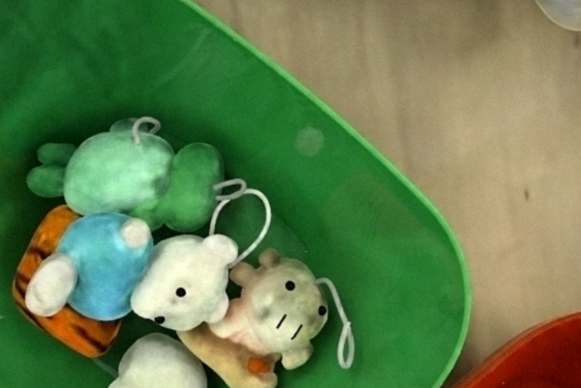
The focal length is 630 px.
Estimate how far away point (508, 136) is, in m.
0.28
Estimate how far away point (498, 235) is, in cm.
28.4
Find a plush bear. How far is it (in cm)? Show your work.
Location: (136, 271)
Edge pixels: (27, 289), (247, 255)
Size in pixels = √((247 - 27)² + (289 - 255)²) = 223 px
Actual size ≈ 8.3 cm
Depth = focal length × actual size / size in pixels = 630 × 8.3 / 223 = 23.4 cm
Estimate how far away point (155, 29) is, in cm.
22.5
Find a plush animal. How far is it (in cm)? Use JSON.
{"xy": [279, 306], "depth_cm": 24.1}
